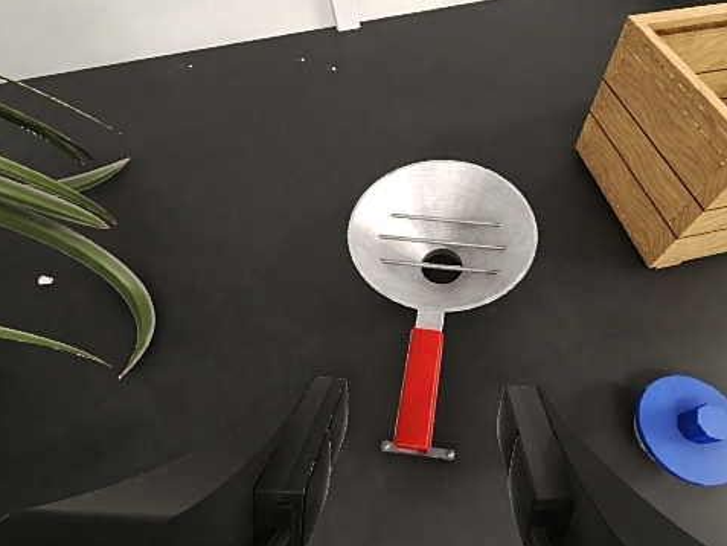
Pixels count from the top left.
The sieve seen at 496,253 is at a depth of 219 mm.
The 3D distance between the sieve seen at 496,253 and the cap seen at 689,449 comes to 146 mm.
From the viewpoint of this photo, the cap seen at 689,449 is 143 mm away.
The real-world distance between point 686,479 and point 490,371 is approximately 110 mm.
